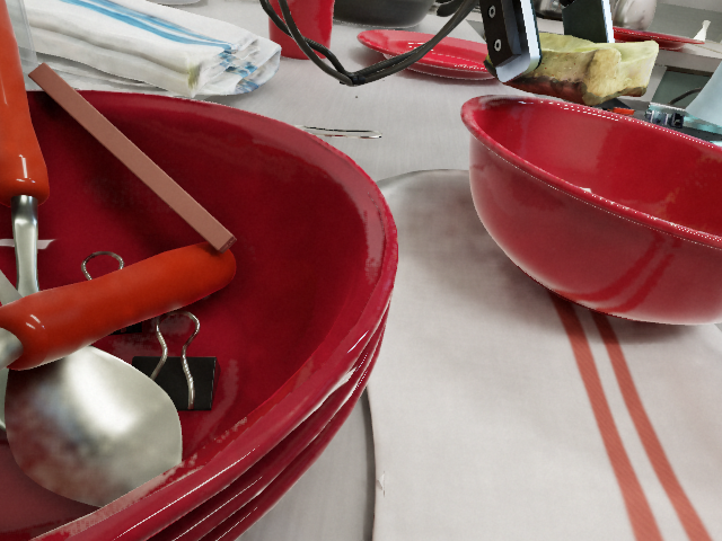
Can you tell how far the surface at <94, 51> is from the camera (m)? Round it. Answer in JSON.
Answer:
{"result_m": 0.30}
dist the yellow green sponge located at <602, 80> to the wooden peg located at <201, 215> (m)? Round it. Answer in JSON.
Answer:
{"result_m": 0.17}
If I'm looking through this camera, how far away is the utensil located at <9, 158> (m)? Round it. Answer in JSON.
Answer:
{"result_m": 0.12}
